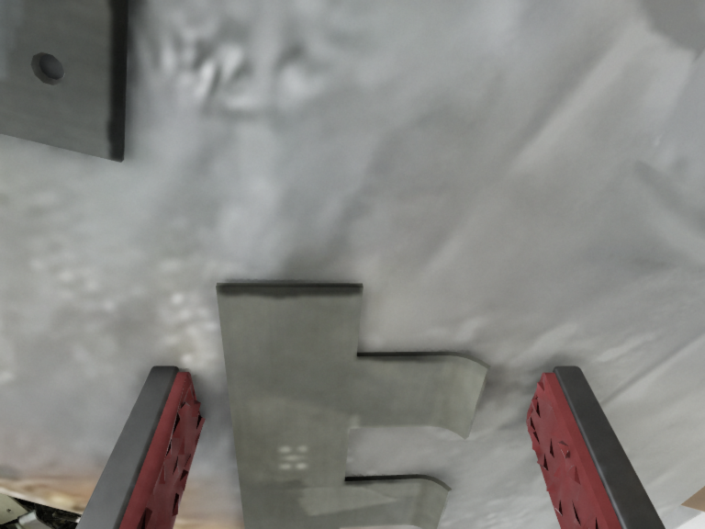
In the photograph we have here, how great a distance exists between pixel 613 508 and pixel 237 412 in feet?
0.229

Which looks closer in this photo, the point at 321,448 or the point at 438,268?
the point at 438,268

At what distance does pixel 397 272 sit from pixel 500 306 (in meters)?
0.023

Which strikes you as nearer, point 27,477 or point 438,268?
point 438,268

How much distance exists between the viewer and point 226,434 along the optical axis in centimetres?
10.8

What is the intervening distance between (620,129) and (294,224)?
5.4cm

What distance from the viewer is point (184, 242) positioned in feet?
0.269

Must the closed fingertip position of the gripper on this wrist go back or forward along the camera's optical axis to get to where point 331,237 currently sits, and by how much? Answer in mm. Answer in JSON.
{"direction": "back", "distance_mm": 19}

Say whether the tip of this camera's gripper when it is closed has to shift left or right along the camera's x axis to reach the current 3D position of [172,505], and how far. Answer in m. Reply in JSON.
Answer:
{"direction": "left", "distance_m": 0.035}

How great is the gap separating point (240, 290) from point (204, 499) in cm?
6.9

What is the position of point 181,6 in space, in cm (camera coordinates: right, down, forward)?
(-2.2, -3.3, 6.3)

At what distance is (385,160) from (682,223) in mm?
56

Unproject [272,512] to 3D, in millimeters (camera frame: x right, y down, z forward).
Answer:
(-21, 63, 124)

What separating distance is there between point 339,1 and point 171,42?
23mm

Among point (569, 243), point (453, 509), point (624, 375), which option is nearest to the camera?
point (569, 243)

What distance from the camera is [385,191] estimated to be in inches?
3.06

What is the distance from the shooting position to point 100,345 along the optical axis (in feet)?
0.308

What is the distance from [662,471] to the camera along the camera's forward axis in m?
0.136

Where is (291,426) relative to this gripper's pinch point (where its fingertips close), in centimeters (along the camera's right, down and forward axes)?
(-1.6, 0.8, 0.4)

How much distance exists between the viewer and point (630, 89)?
2.86 inches

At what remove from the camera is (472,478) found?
127mm

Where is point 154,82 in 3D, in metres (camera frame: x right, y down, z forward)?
(-0.028, -0.025, 0.068)

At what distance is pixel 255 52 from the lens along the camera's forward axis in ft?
0.215

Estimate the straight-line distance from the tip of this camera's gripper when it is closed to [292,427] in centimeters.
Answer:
1.8

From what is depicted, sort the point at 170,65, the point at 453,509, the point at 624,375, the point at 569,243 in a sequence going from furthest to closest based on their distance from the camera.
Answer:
the point at 453,509, the point at 624,375, the point at 569,243, the point at 170,65

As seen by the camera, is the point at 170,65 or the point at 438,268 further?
the point at 438,268

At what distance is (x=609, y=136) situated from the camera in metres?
0.076
